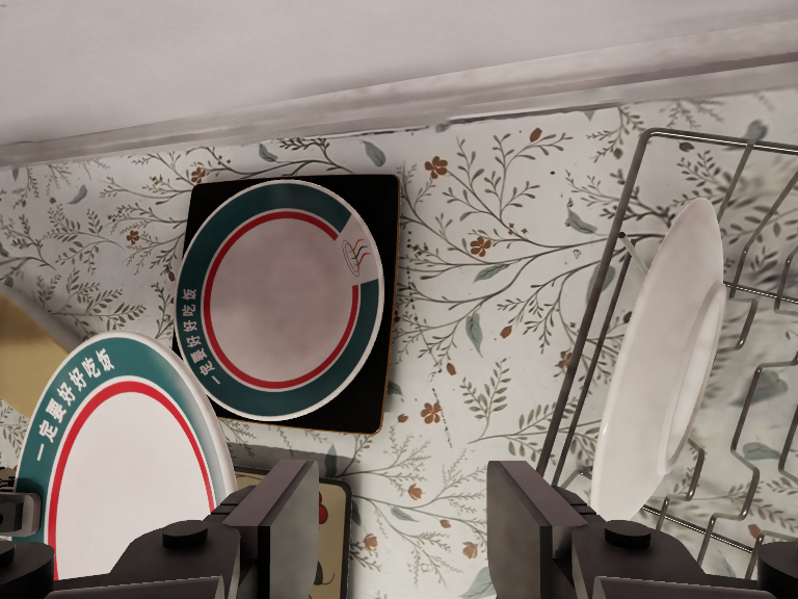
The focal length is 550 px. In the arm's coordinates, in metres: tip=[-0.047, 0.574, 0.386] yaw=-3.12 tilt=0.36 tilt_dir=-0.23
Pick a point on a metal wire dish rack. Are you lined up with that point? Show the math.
Metal wire dish rack: pixel (773, 146)
Going straight down, the gripper lands at: (548, 411)
Offset right in the image: about 0.117 m
Offset up in the image: about 0.134 m
Image right, in the arm's axes = (cos(yaw), sin(yaw)) = (cos(-3.12), sin(-3.12)) = (-1.000, -0.022)
Image up, in the arm's axes = (-sin(yaw), cos(yaw)) = (0.022, -1.000)
Move = offset right * image right + offset up * image up = 0.117 * (-1.000, -0.022) + 0.134 * (0.022, -1.000) = (-0.114, -0.137) m
New position = tip + move = (-0.047, 0.574) + (-0.114, -0.137) = (-0.161, 0.437) m
Length of the move = sqrt((-0.114)^2 + (-0.137)^2) = 0.178 m
Lined up (within 0.02 m)? 0.178 >= 0.02, so no
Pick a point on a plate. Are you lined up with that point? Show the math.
Plate: pixel (293, 289)
Going straight down, the gripper lands at: (548, 411)
Offset right in the image: about -0.201 m
Offset up in the image: about 0.095 m
Image right, in the arm's axes = (cos(yaw), sin(yaw)) = (cos(-3.12), sin(-3.12)) = (-1.000, -0.022)
Image up, in the arm's axes = (-sin(yaw), cos(yaw)) = (0.022, -1.000)
Move = offset right * image right + offset up * image up = -0.201 * (-1.000, -0.022) + 0.095 * (0.022, -1.000) = (0.203, -0.091) m
New position = tip + move = (-0.047, 0.574) + (0.203, -0.091) = (0.156, 0.483) m
Length of the move = sqrt(0.203^2 + (-0.091)^2) = 0.222 m
Lined up (within 0.02 m)? 0.222 >= 0.02, so no
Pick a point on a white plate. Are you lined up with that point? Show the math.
White plate: pixel (663, 396)
Going straight down, the gripper lands at: (548, 411)
Offset right in the image: about 0.060 m
Offset up in the image: about 0.017 m
Image right, in the arm's axes = (cos(yaw), sin(yaw)) = (cos(-3.12), sin(-3.12)) = (-1.000, -0.022)
Image up, in the arm's axes = (-sin(yaw), cos(yaw)) = (0.022, -1.000)
Move = offset right * image right + offset up * image up = 0.060 * (-1.000, -0.022) + 0.017 * (0.022, -1.000) = (-0.060, -0.018) m
New position = tip + move = (-0.047, 0.574) + (-0.060, -0.018) = (-0.107, 0.556) m
Length of the move = sqrt((-0.060)^2 + (-0.018)^2) = 0.063 m
Lined up (within 0.02 m)? 0.063 >= 0.02, so no
